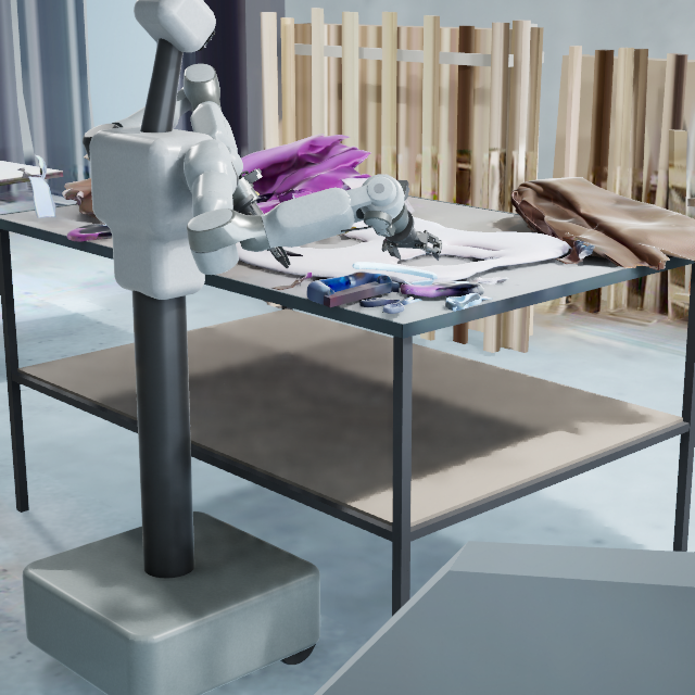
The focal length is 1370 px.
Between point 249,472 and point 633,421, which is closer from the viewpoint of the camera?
point 249,472

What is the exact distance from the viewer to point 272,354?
4.602 meters

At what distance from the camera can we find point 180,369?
3356 millimetres

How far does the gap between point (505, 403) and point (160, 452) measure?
46.07 inches

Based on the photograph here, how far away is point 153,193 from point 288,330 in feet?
5.962

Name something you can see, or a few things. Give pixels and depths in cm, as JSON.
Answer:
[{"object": "scissors", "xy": [396, 304], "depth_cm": 316.2}, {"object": "brown folded cloth", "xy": [603, 215], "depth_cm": 382.7}, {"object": "white strip", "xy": [40, 196], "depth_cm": 424.4}]

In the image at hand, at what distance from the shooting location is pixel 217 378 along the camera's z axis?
4342 millimetres

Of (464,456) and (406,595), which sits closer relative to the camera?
(406,595)

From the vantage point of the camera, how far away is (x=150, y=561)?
137.14 inches

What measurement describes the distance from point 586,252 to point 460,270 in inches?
14.86

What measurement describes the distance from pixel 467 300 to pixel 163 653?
1086mm

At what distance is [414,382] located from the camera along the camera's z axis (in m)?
4.290

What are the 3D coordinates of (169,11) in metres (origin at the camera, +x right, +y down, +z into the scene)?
(-0.397, -0.752, 3.076)

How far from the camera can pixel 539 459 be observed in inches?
142.84

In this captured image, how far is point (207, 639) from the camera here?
3.296 m

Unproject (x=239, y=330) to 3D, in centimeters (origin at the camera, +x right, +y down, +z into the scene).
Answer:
(-38.5, -6.0, 489.9)

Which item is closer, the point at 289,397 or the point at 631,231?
the point at 631,231

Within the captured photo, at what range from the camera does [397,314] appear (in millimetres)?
3120
